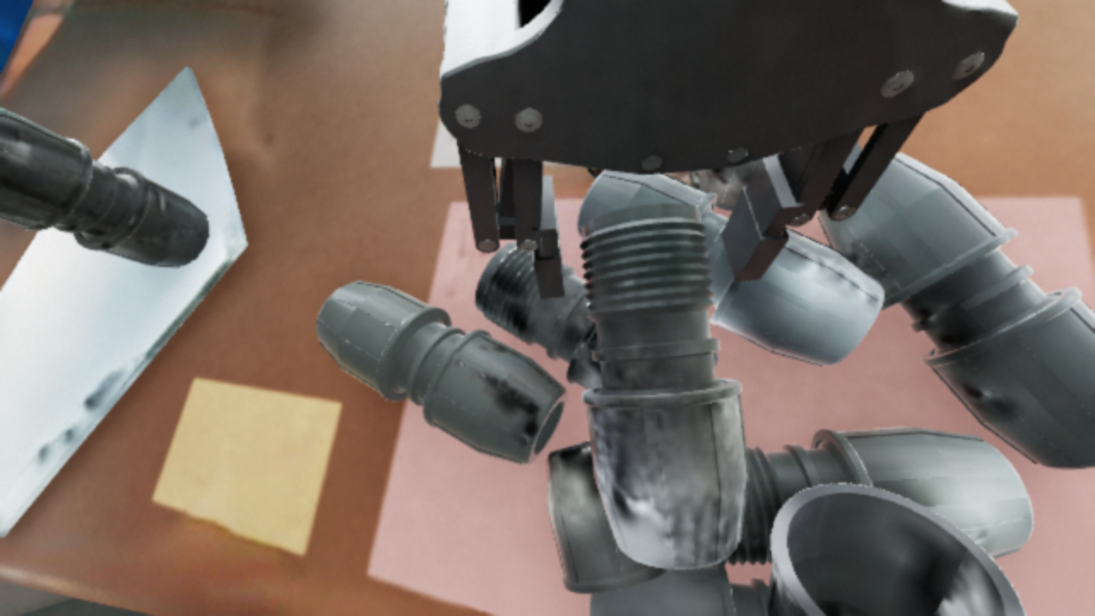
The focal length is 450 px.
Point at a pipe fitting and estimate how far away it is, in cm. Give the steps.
Pixel: (695, 421)
Endpoints: (632, 207), (690, 569)
Apparent size = √((690 - 632)² + (569 - 207)²) = 367 px
Actual size ≈ 9.6 cm
Distance from the camera = focal length · actual size / apparent size = 450 · 9.6 / 367 = 11.8 cm
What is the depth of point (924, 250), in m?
0.152
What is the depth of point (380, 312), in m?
0.192
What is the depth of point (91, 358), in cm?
26.5
